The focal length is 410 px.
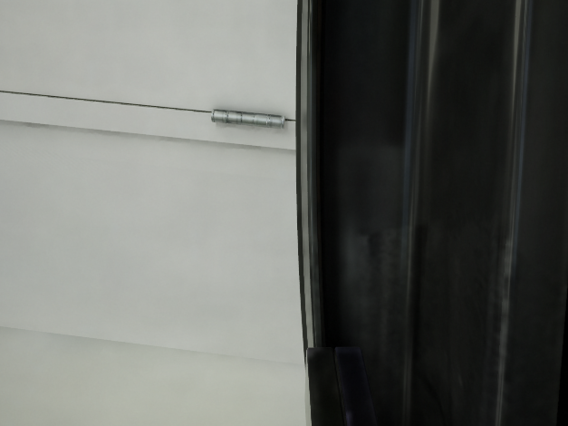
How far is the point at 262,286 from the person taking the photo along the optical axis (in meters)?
0.883

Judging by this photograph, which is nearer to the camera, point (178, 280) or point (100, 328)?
point (178, 280)

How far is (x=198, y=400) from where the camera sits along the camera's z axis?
0.884 metres

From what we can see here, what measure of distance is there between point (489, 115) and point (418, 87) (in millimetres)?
34

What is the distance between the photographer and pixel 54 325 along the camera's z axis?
3.295ft

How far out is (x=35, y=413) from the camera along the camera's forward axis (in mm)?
830

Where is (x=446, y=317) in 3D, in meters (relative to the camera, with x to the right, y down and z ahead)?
(0.045, 0.029, 0.113)

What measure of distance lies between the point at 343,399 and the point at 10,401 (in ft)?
3.354

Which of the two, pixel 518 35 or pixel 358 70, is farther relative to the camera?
pixel 358 70

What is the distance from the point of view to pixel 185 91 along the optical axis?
68.2cm

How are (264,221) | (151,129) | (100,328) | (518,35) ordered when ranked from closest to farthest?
1. (518,35)
2. (151,129)
3. (264,221)
4. (100,328)

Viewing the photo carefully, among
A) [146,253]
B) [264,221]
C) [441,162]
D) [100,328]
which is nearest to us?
[441,162]

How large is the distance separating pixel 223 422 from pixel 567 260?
89.1cm

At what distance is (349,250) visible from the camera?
12.5 cm

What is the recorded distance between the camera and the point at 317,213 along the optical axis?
0.346 feet

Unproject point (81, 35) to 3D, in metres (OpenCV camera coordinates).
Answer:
(-0.325, -0.285, 0.654)

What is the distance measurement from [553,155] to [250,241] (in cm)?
76.1

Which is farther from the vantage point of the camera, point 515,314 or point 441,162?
point 441,162

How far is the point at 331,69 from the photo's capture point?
121mm

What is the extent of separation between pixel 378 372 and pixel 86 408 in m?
0.919

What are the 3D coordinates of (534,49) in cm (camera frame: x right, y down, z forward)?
(5.0, -3.2, 8.1)

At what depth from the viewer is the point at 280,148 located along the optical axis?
2.332ft

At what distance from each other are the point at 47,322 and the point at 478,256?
1.133 meters
